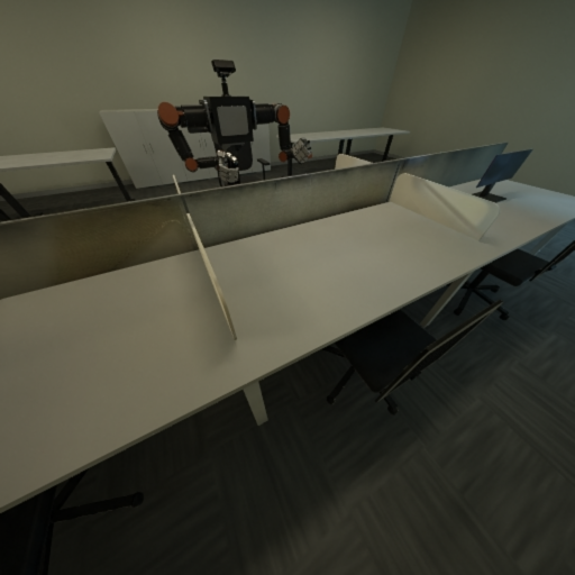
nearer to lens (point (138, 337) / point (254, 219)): point (138, 337)
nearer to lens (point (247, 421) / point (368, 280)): point (368, 280)
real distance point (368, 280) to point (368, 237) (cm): 37.5
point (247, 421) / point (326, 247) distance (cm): 106.0
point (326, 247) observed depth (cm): 106.5
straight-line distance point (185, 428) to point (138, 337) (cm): 75.1
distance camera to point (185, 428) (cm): 110.8
